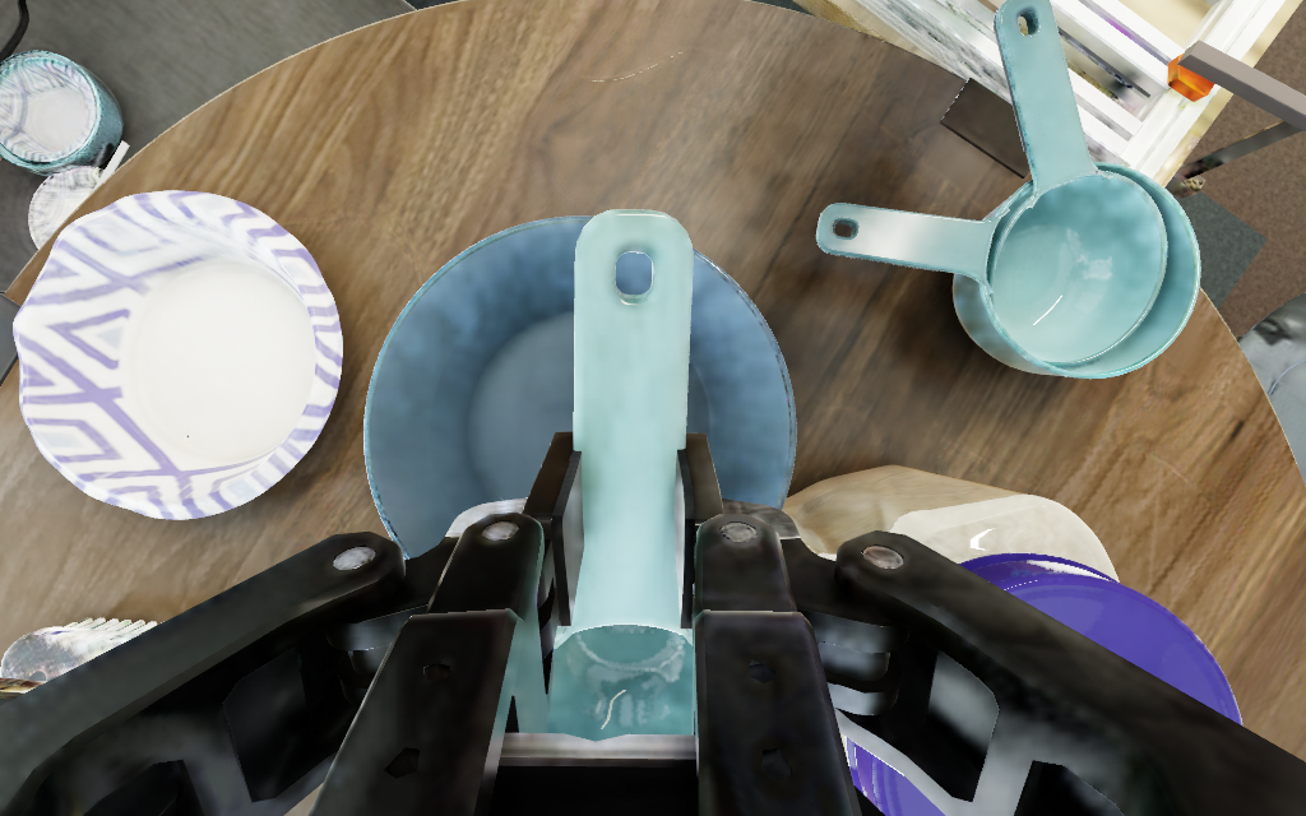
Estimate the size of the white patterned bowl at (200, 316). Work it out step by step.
Real size ≈ 14.9 cm
Edge pixels: (101, 500), (255, 209)
Size in the image = √((255 - 101)² + (500 - 209)²) = 329 px
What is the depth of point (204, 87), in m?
0.938
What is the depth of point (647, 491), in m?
0.116
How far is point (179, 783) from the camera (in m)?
0.064
